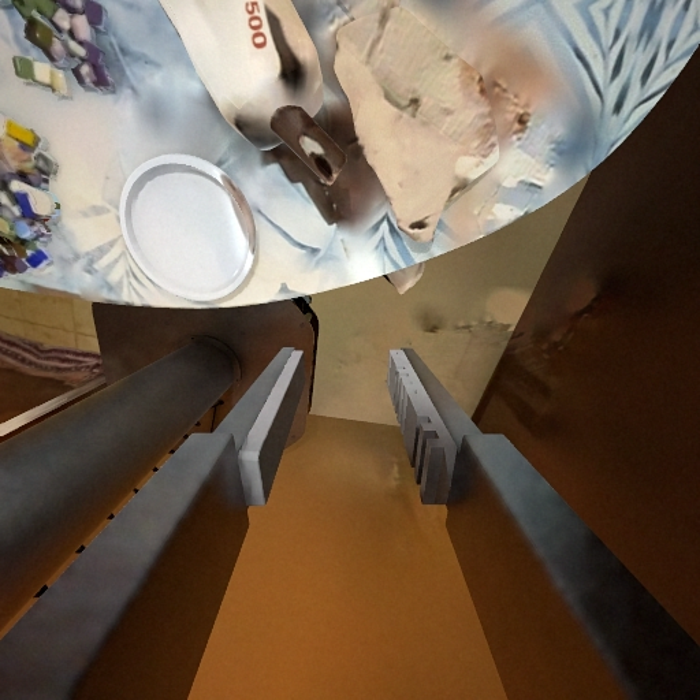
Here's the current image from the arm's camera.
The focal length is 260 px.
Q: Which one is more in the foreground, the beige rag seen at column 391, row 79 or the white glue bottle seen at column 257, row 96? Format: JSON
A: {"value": "white glue bottle"}
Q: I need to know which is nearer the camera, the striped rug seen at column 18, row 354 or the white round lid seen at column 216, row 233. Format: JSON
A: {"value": "white round lid"}
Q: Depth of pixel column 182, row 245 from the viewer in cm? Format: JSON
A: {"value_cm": 24.1}
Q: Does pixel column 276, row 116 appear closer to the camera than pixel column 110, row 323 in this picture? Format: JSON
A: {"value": true}
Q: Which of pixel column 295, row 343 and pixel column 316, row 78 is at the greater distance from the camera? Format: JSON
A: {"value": "pixel column 295, row 343"}
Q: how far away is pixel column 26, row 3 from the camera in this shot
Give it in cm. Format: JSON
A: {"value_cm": 18.6}
